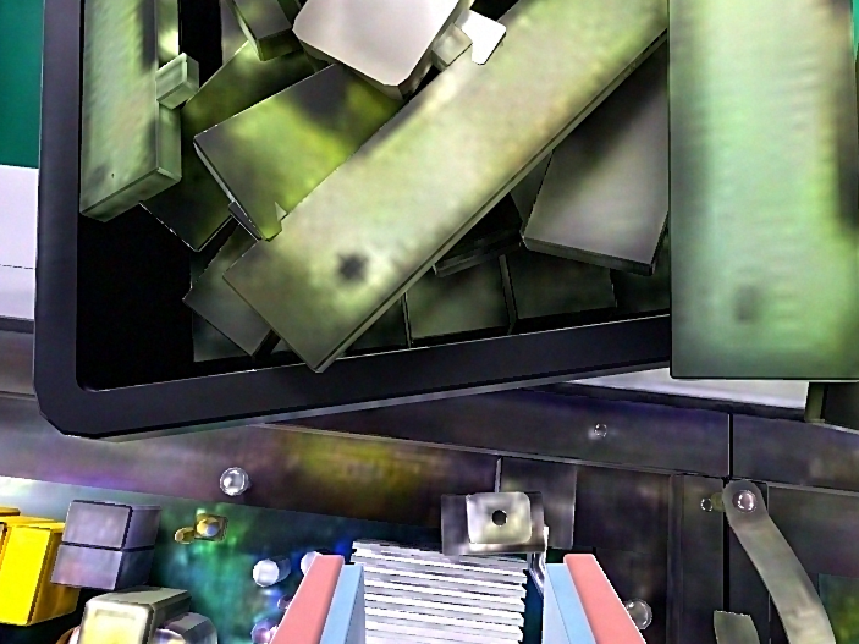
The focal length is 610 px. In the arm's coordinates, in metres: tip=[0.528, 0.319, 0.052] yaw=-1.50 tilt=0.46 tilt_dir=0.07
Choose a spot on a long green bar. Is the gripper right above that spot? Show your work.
Long green bar: pixel (479, 159)
Spot straight below the gripper: (447, 570)
Gap right in the image: about 0.004 m
Gap up in the image: about 0.075 m
Image right, in the arm's axes = (cos(yaw), sin(yaw)) = (cos(-1.50), sin(-1.50)) = (0.071, -0.997)
Image up, in the arm's axes = (-sin(yaw), cos(yaw)) = (0.997, 0.071)
Move = gap right * image right + gap up * image up = 0.004 * (0.071, -0.997) + 0.075 * (0.997, 0.071) = (0.075, 0.001) m
New position = tip + move = (0.528, 0.319) + (0.075, 0.001) = (0.603, 0.320) m
Length of the move = sqrt(0.075^2 + 0.001^2) = 0.075 m
Lined up (within 0.02 m)? 0.075 >= 0.02, so no
